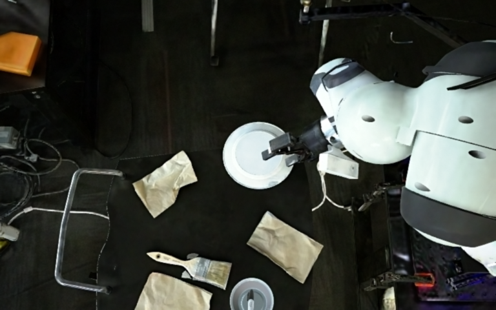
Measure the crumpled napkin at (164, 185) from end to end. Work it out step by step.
Actual size ≈ 15.3 cm
Edges: (142, 201), (192, 168)
Size in pixels = √((192 - 142)² + (201 - 168)²) = 60 px
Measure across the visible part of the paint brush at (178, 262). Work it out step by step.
Actual size ≈ 20.1 cm
Edges: (148, 255), (228, 276)
Size in pixels = √((228 - 148)² + (276 - 255)²) = 83 px
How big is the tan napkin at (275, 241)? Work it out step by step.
Actual size ≈ 16.3 cm
Edges: (255, 228), (313, 264)
Size in pixels = √((313 - 255)² + (264 - 228)²) = 68 px
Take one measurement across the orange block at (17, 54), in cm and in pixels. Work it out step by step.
Actual size ≈ 14.0 cm
Edges: (14, 73), (21, 33)
Size in pixels = √((21 - 14)² + (73 - 33)²) = 41 px
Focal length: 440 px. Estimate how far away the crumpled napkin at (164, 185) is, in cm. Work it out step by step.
Depth = focal length · actual size / size in pixels = 440 · 15.3 / 60 = 112.2 cm
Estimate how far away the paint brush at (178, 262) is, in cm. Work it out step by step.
Depth = focal length · actual size / size in pixels = 440 · 20.1 / 83 = 106.6 cm
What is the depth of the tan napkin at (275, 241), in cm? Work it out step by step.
Depth = focal length · actual size / size in pixels = 440 · 16.3 / 68 = 105.5 cm
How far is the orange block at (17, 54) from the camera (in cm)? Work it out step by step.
Depth = focal length · actual size / size in pixels = 440 · 14.0 / 41 = 150.2 cm
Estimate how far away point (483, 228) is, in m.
0.428
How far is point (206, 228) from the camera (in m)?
1.093
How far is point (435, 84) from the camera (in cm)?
46.1
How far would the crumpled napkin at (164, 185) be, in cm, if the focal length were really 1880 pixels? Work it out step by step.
Depth = focal length · actual size / size in pixels = 1880 · 15.3 / 60 = 479.4 cm
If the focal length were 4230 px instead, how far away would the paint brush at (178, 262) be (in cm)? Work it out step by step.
Depth = focal length · actual size / size in pixels = 4230 · 20.1 / 83 = 1024.4 cm
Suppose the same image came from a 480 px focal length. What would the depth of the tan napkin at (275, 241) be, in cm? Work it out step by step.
Depth = focal length · actual size / size in pixels = 480 · 16.3 / 68 = 115.1 cm
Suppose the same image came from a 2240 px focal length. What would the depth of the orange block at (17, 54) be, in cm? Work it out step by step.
Depth = focal length · actual size / size in pixels = 2240 · 14.0 / 41 = 764.9 cm
